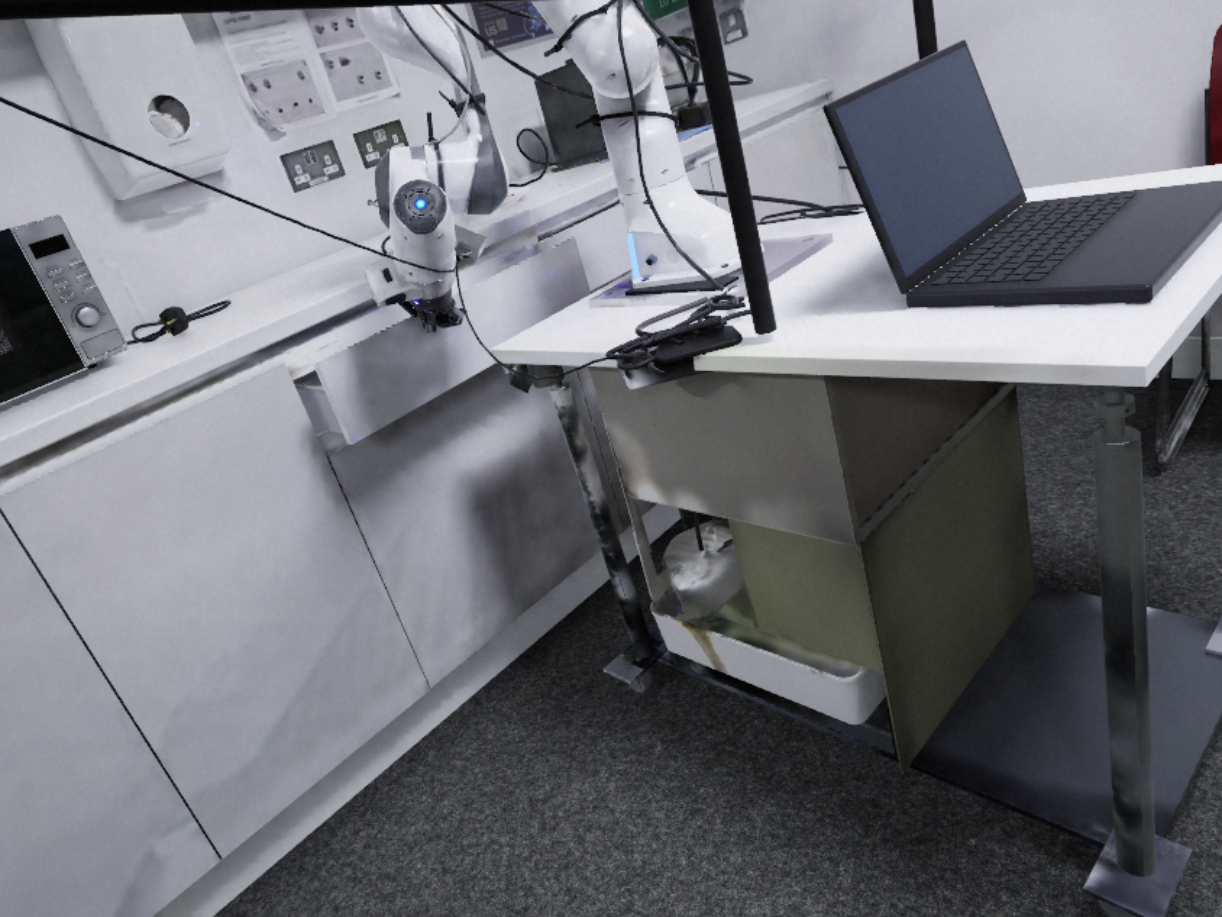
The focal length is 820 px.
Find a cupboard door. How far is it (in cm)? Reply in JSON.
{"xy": [149, 543], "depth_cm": 123.3}
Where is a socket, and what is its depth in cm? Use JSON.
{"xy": [288, 161], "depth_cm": 189.7}
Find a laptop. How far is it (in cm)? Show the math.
Location: (1121, 252)
Edges: (826, 119), (1165, 284)
Size in the image = sqrt((1165 - 826)^2 + (284 - 119)^2) = 377 px
Physical size: about 35.9 cm
Depth = focal length * physical size / size in the image = 820 * 35.9 / 377 = 78.1 cm
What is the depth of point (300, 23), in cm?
188.3
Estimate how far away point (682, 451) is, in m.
1.201
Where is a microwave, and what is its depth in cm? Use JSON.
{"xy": [31, 304], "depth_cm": 131.6}
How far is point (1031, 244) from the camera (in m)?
0.927
